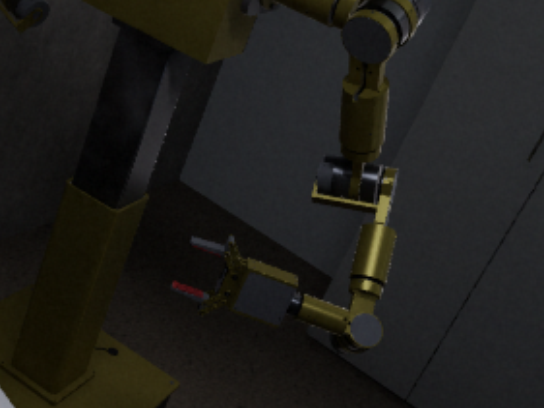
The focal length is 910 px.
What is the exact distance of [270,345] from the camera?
3144mm

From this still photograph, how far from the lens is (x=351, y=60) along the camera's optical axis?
160.7 cm

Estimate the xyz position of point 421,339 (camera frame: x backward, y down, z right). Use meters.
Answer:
(-3.009, 0.433, 0.469)

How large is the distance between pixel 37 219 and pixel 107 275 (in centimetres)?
130.1

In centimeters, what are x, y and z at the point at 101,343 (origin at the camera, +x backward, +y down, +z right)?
(-232.9, 36.2, -44.0)

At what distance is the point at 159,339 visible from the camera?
292.7 cm

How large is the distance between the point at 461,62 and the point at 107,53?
1.133 metres

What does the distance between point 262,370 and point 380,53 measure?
165.5 cm

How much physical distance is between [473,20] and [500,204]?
1.774 feet

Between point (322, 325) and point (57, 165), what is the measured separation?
175.4 cm

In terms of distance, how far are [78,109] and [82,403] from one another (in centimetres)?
124.8

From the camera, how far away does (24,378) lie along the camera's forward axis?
208.3 cm

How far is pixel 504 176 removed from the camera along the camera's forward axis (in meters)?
2.767

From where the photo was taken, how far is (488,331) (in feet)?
9.502

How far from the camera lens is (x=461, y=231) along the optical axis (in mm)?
2864

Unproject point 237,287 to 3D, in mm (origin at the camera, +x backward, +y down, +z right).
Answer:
(-1591, 145, -62)

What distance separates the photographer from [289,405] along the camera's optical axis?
2.897m

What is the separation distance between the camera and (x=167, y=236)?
3516 millimetres
